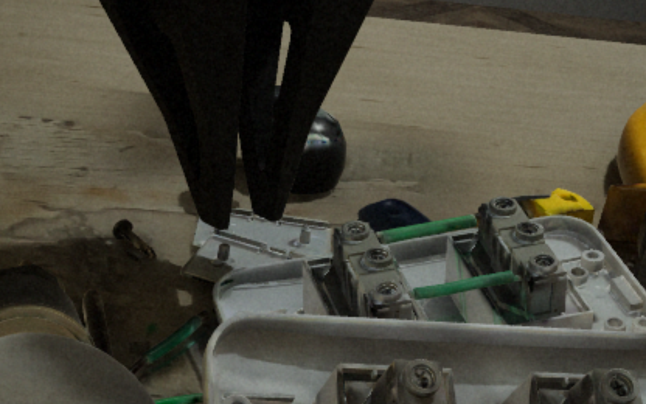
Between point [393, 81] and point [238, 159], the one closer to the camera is point [238, 159].
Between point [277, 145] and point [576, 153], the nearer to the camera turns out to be point [277, 145].
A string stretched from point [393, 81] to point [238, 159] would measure 10.9 centimeters.
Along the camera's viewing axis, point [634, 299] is 41.5 centimeters out.
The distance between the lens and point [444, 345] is 33.0 centimeters.
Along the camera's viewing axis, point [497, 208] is 40.7 centimeters out.
